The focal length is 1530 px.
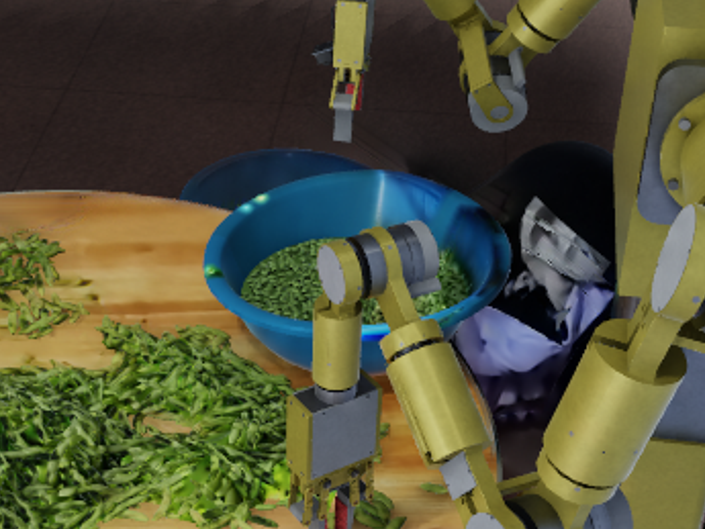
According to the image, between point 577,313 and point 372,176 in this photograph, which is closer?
point 372,176

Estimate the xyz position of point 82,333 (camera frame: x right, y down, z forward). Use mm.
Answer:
(-359, 92, 2016)

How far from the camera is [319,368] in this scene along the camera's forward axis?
5.006 feet

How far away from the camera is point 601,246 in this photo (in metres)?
2.993

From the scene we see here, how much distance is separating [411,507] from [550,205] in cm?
131.7

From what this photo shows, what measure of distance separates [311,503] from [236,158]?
46.87 inches

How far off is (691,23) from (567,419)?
378mm

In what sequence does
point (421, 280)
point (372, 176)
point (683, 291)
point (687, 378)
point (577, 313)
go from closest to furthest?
point (683, 291)
point (421, 280)
point (687, 378)
point (372, 176)
point (577, 313)

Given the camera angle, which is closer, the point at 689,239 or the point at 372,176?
the point at 689,239

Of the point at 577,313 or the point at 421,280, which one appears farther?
the point at 577,313

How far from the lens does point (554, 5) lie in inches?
77.85

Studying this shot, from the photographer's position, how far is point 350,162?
275.0cm

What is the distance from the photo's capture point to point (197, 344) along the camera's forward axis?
199.0cm

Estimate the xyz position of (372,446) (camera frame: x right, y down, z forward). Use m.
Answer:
(0.021, 0.191, 1.610)

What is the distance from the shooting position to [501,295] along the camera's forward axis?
9.604ft

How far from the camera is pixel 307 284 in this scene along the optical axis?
2.038m

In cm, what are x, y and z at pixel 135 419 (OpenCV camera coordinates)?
(-26.6, 19.0, 185.9)

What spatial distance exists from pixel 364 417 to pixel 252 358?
0.432 metres

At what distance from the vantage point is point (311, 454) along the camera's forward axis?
5.118 feet

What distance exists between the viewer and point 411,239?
1485mm

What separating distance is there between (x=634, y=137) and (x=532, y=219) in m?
1.147

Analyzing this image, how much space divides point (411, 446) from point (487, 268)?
27.2 cm

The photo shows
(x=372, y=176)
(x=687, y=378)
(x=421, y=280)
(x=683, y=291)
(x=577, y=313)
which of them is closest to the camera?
(x=683, y=291)
